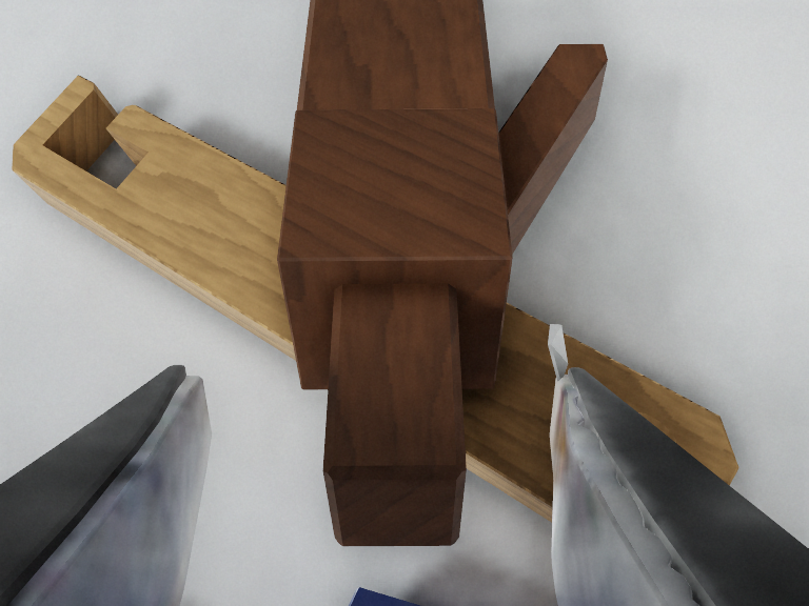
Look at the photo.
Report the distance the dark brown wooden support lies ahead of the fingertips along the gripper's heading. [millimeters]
15 millimetres

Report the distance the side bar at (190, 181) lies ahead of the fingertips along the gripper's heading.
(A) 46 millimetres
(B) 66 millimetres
B

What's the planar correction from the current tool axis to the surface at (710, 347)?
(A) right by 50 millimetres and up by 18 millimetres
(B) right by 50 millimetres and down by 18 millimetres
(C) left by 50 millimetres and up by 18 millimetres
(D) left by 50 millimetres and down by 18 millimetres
B

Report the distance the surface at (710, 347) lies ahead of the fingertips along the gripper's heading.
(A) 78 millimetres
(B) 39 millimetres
B

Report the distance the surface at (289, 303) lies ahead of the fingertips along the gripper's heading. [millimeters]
18 millimetres

